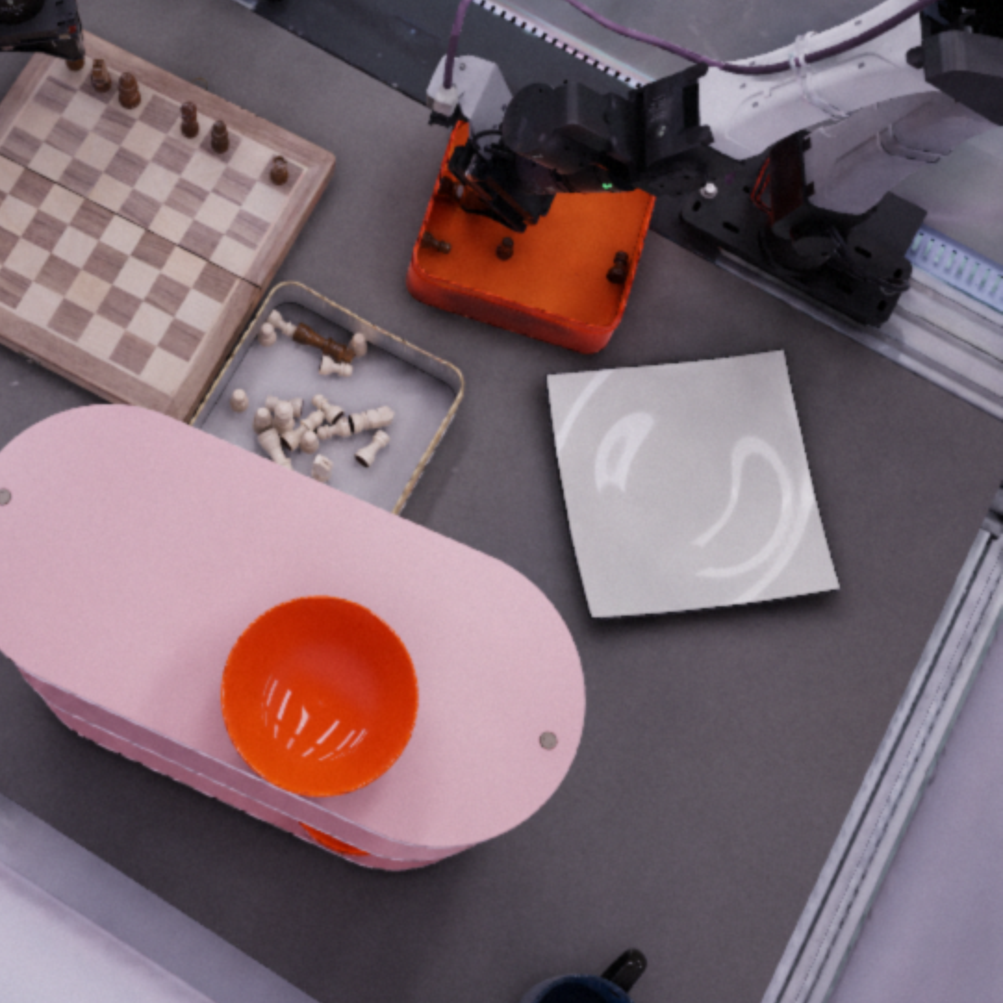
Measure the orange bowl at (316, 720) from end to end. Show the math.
Actual size ~ 11.2 cm
Endpoints: (319, 595), (319, 796)
Size in the image = 796 - 595 = 201 px
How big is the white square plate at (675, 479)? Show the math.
Actual size ~ 21.3 cm
Endpoints: (674, 361), (710, 609)
Size in the image = sqrt((710 - 674)**2 + (609 - 361)**2) = 251 px
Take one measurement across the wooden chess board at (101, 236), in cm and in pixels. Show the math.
Actual size ~ 30.1 cm
Endpoints: (29, 362), (194, 78)
Size in the image = sqrt((194 - 29)**2 + (362 - 78)**2) = 328 px
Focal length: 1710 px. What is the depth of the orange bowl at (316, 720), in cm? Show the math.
Depth = focal length * actual size / size in the image = 1710 * 11.2 / 201 = 95.3 cm
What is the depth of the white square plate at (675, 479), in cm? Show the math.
Depth = focal length * actual size / size in the image = 1710 * 21.3 / 251 = 145.1 cm
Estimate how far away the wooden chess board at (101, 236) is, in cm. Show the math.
Depth = focal length * actual size / size in the image = 1710 * 30.1 / 328 = 156.9 cm
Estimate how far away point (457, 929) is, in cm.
132.1
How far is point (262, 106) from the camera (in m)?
1.57
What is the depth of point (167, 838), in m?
1.34
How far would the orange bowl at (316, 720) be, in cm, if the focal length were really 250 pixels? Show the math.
Depth = focal length * actual size / size in the image = 250 * 11.2 / 201 = 13.9 cm
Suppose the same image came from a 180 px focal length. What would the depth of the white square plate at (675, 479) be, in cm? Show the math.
Depth = focal length * actual size / size in the image = 180 * 21.3 / 251 = 15.3 cm
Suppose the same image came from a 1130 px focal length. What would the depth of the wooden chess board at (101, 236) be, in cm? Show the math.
Depth = focal length * actual size / size in the image = 1130 * 30.1 / 328 = 103.7 cm
